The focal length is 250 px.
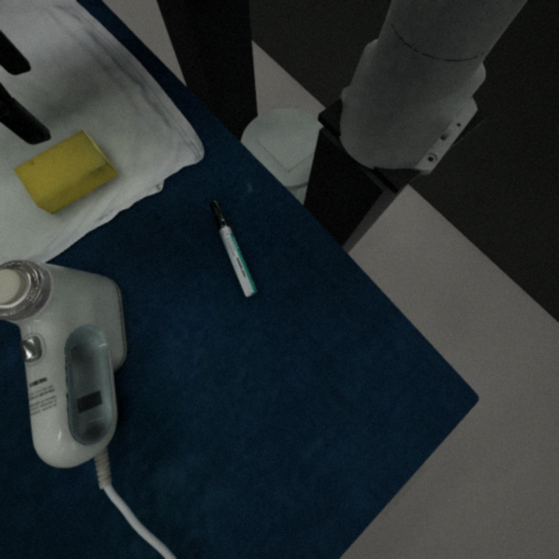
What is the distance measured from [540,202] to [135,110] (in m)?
1.651

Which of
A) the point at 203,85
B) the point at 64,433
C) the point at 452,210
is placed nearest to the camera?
the point at 64,433

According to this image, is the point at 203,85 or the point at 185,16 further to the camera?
the point at 203,85

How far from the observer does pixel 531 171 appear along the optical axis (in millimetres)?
1208

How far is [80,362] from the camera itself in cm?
26.8

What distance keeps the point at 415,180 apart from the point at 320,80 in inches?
28.68

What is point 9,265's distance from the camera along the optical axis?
225 mm

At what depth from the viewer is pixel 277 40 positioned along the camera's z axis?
137.2 centimetres

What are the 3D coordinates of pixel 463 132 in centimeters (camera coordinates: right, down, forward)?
(28.0, -22.4, 37.9)

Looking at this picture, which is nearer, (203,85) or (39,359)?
(39,359)

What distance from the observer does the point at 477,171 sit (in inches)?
47.37

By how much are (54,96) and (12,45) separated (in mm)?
184

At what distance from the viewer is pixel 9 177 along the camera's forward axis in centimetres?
35.4

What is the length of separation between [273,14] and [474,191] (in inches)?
57.90

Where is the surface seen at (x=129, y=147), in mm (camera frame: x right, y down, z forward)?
(-222, -196, 369)

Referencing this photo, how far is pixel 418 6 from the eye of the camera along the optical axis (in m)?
0.214

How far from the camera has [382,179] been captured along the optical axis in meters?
0.367
